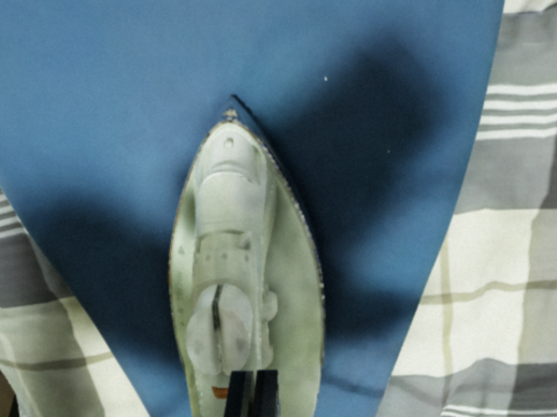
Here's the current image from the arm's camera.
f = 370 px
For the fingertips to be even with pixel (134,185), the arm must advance 16 cm.
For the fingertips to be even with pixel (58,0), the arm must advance 18 cm.
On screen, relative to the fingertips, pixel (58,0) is higher.
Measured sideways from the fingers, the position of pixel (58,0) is 12 cm to the left.
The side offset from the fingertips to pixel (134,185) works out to 10 cm to the left.
